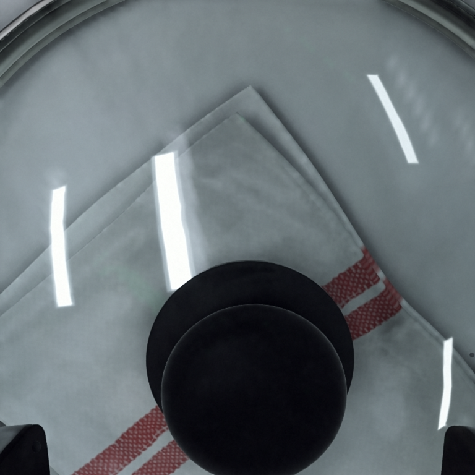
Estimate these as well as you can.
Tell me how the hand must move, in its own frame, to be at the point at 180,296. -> Should be 1.7 cm to the left, 1.7 cm up and 3.8 cm forward.
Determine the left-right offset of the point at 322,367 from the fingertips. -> 1.9 cm to the right to line up with the point at 322,367.
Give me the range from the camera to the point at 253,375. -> The camera is 9.7 cm from the point at 253,375.
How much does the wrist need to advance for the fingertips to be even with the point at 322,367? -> That'd be 1.5 cm.
